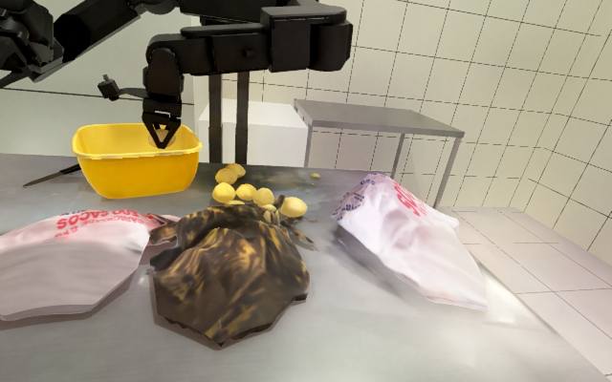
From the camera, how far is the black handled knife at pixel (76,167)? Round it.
By my estimate, the black handled knife at pixel (76,167) is 64 centimeters from the camera.

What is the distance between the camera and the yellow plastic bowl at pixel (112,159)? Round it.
The yellow plastic bowl at pixel (112,159) has a depth from the camera of 50 centimeters.

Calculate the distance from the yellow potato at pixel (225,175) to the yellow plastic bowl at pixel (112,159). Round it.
The yellow potato at pixel (225,175) and the yellow plastic bowl at pixel (112,159) are 21 centimeters apart.

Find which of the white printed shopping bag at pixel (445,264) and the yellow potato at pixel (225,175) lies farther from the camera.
Depth comparison of the white printed shopping bag at pixel (445,264) and the yellow potato at pixel (225,175): the farther is the yellow potato.

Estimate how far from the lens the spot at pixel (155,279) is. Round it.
The camera depth at the spot at pixel (155,279) is 37 centimeters.

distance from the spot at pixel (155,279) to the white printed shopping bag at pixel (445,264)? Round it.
The spot at pixel (155,279) and the white printed shopping bag at pixel (445,264) sit about 38 centimeters from each other.

